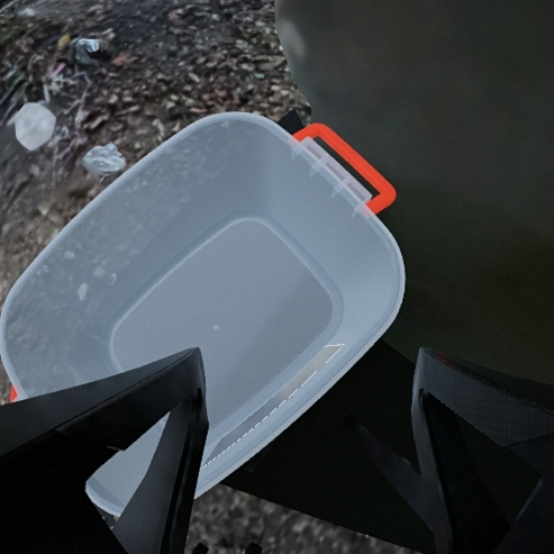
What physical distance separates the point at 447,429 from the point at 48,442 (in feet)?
0.27

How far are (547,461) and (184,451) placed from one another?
75 mm

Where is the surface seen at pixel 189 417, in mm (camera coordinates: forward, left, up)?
(84, 22, -35)

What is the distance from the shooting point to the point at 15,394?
0.23 meters

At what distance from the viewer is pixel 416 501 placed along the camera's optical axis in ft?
1.29

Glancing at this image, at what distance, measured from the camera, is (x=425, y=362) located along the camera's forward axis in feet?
0.27

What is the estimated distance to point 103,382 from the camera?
0.188 ft

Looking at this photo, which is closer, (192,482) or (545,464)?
(545,464)

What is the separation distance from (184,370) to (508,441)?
67mm

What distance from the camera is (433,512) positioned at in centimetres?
6.5

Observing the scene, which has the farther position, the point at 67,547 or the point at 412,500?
the point at 412,500

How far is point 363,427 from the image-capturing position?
0.85 m

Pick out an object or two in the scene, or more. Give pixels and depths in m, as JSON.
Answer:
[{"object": "clear plastic storage container", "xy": [248, 269], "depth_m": 0.420}, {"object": "small white scrap", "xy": [110, 161], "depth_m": 1.361}]

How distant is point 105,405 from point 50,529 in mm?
20

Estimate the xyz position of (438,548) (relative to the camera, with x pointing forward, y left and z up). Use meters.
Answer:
(0.059, -0.036, -0.061)

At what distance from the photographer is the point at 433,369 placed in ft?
0.25

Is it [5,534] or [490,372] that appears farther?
[490,372]

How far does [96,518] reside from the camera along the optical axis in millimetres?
40
